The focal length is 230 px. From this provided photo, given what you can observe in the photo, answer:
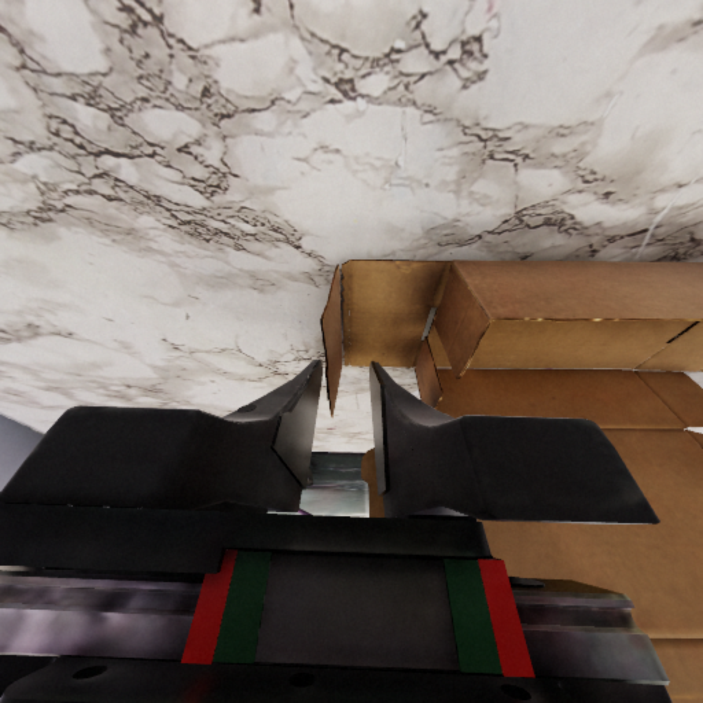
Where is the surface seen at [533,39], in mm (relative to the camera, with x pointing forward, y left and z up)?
(74, -58, 100)

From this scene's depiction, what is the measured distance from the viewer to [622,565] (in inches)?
4.44

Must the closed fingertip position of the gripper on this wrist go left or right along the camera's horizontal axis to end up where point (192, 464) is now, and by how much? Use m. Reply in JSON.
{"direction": "left", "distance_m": 0.019}

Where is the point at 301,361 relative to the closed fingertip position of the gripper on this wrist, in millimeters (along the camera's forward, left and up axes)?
(51, 38, -4)

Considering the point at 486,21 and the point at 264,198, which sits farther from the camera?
the point at 264,198

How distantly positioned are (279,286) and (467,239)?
0.106 m

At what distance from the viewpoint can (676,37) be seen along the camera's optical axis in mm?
74

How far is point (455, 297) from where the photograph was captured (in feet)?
0.390

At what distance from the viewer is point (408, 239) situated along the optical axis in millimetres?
120

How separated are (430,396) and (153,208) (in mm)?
178

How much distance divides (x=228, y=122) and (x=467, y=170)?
0.097 m

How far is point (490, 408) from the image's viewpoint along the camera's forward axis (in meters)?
0.167

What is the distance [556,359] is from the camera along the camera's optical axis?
7.15 inches

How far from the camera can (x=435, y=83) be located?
81mm

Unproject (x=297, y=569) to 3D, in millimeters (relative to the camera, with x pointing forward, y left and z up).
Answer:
(24, 6, -23)

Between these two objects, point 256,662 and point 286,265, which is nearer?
point 256,662

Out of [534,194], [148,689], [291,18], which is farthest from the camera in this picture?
[534,194]

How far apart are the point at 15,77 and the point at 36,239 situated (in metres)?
0.072

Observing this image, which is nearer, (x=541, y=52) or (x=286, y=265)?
(x=541, y=52)

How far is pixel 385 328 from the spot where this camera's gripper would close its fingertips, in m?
0.039

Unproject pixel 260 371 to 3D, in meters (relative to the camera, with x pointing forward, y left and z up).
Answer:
(0.200, 0.078, -0.017)

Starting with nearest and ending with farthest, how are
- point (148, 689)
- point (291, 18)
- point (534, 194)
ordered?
point (148, 689)
point (291, 18)
point (534, 194)

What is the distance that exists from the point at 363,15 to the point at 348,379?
187 mm

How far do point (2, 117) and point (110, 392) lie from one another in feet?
0.700

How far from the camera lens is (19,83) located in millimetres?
82

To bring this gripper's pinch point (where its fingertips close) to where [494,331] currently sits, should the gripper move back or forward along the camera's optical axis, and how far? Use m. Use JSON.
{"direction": "forward", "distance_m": 0.022}

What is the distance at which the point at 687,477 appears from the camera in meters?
0.138
